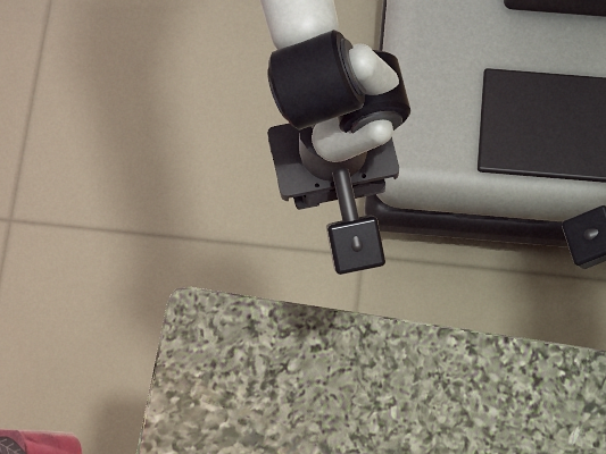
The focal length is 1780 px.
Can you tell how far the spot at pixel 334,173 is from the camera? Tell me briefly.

Roughly 1.47 meters from the viewpoint.

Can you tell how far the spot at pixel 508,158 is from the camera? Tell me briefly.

Roughly 2.34 meters from the viewpoint.

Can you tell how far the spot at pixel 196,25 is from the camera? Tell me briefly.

Roughly 2.64 meters from the viewpoint.

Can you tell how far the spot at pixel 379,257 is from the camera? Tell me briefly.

Roughly 1.46 meters from the viewpoint.

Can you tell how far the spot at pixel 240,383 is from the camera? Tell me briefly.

Roughly 1.70 meters from the viewpoint.

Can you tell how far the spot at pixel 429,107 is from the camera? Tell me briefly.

Roughly 2.37 meters from the viewpoint.

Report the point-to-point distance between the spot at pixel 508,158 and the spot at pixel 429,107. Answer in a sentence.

It's about 0.13 meters.

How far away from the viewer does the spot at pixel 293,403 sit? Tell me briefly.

Around 1.69 meters.

